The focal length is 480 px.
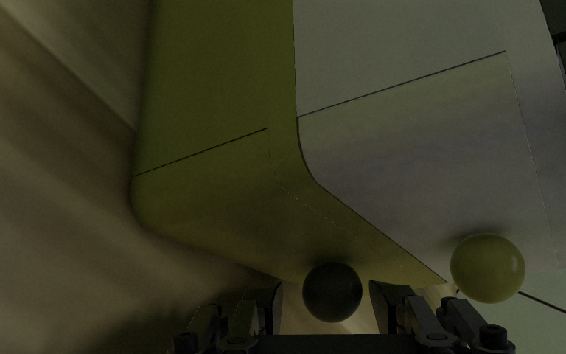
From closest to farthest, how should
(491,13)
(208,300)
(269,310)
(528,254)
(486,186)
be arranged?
(491,13)
(486,186)
(269,310)
(208,300)
(528,254)

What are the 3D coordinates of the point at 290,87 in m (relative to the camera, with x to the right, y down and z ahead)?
(0.002, -0.029, 0.154)

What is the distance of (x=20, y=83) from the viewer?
0.15 meters

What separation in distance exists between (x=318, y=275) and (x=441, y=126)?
0.375 feet

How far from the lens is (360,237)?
201 mm

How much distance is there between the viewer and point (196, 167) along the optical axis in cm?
16.3

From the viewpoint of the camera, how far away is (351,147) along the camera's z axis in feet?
0.45

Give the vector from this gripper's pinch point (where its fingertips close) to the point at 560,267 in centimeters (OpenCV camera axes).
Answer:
(12.7, -0.6, 2.0)

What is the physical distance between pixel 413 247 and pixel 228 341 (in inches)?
4.58

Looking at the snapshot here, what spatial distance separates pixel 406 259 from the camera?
0.774ft

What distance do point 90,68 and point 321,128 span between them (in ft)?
0.30

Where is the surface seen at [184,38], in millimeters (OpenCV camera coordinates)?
(-39, -55, 192)

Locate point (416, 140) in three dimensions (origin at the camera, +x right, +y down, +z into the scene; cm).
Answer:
(3.6, -1.0, 13.1)

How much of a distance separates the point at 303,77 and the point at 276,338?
8.1 cm

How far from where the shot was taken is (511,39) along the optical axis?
0.12 meters

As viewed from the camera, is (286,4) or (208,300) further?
(208,300)

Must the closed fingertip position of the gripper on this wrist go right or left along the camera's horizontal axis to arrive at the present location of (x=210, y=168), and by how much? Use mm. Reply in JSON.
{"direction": "left", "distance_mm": 45}

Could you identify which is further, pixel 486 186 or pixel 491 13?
pixel 486 186

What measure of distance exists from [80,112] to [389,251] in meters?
0.14

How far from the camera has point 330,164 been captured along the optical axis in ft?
0.47

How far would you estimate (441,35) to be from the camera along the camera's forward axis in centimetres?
13.2

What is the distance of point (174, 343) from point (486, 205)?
0.12 metres

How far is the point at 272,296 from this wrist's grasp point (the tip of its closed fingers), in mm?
51

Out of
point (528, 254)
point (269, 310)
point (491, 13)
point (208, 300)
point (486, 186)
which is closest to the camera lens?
point (491, 13)

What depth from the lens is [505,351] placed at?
114mm

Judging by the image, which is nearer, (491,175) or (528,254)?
(491,175)
